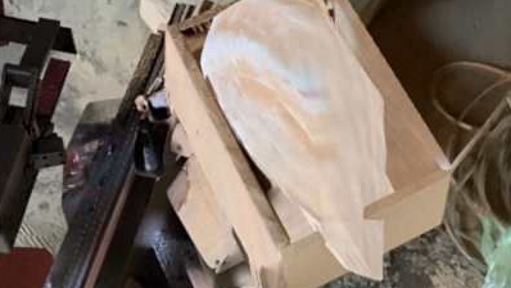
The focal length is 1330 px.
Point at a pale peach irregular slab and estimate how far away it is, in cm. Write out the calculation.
Position in the image: (276, 97)
Opposite edges: (254, 170), (383, 102)
Apparent span = sqrt((383 - 254)^2 + (170 - 102)^2) = 146 px
Real span: about 14.3 cm
Distance = focal length * real span / apparent span = 1330 * 14.3 / 146 = 130.3 cm
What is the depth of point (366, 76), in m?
1.267
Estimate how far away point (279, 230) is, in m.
1.182
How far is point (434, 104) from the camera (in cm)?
273.9
